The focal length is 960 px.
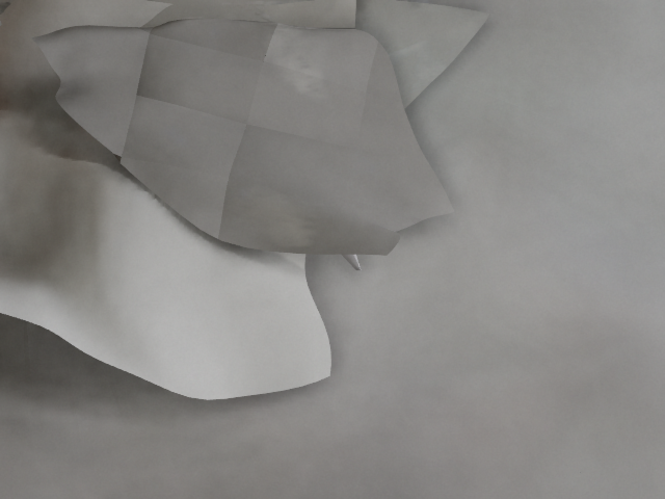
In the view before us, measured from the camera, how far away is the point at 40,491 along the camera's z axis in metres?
0.449

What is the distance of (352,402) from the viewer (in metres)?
0.466

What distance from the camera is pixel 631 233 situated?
492 millimetres

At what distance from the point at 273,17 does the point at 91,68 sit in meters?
0.112

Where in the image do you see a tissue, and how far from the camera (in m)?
(295, 112), 0.461 m

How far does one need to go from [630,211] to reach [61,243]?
0.930 feet

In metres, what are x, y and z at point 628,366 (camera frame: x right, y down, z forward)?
(0.147, 0.058, 0.476)

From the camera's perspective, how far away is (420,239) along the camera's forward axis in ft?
1.595

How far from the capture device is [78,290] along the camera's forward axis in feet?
1.352

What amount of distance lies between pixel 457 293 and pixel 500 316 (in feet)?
0.079

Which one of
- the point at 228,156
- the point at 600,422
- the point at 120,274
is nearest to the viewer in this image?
the point at 120,274

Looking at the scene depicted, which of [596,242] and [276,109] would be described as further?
[596,242]

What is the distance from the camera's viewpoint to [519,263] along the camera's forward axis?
1.593ft

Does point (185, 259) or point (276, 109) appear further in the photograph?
point (276, 109)

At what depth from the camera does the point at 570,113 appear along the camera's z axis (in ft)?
1.659

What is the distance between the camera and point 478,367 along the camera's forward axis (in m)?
0.472

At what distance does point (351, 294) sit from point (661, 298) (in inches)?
6.19

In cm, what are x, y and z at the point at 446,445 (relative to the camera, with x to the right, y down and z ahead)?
(5.5, 9.5, 46.3)
